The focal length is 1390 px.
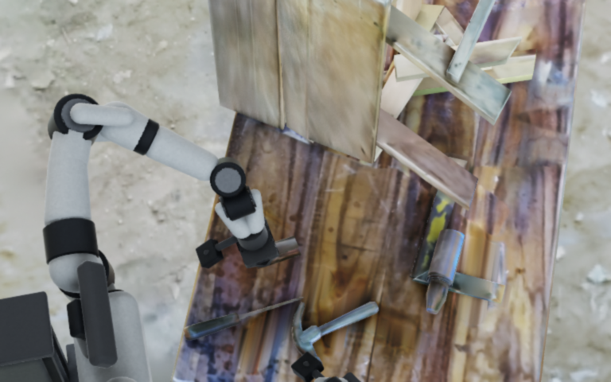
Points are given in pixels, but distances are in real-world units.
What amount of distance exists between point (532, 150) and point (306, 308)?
0.592m

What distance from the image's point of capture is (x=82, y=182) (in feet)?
7.709

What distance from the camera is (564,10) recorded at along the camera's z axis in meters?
3.070

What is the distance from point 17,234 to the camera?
143.76 inches

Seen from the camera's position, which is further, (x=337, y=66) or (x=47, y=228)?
(x=337, y=66)

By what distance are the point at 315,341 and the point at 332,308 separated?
0.274ft

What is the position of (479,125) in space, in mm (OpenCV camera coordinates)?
(366, -138, 2931)

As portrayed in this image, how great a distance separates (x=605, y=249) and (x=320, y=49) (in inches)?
54.25

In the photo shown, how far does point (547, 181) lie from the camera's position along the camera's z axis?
2866 millimetres

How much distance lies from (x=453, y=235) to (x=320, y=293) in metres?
0.286

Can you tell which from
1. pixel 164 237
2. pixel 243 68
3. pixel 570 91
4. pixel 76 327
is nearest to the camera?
pixel 76 327

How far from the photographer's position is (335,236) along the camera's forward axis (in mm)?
2809

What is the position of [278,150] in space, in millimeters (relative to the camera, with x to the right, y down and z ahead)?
(-56, -86, 2905)

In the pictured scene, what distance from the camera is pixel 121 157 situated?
3764 millimetres

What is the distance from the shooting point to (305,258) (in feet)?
9.141

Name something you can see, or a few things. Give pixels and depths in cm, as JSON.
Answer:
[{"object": "brown cylinder", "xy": [452, 242], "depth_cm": 273.5}, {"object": "dark handled chisel", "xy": [194, 332], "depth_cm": 268.6}]

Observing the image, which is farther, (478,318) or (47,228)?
(478,318)

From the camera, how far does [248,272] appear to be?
2.772 meters
